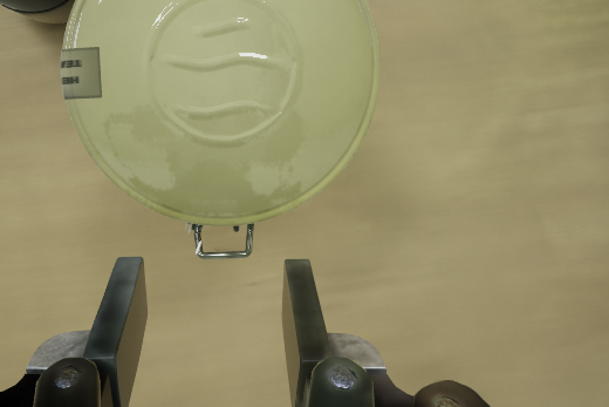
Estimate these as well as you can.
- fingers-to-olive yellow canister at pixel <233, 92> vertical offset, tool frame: Up by 5.2 cm
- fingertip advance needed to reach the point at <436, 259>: 15.0 cm
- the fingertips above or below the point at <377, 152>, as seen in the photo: Below
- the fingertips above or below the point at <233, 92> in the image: Below
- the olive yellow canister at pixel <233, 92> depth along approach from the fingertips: 1.7 cm
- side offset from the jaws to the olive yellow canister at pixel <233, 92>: Right by 0.6 cm
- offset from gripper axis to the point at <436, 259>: Right by 13.6 cm, down by 10.0 cm
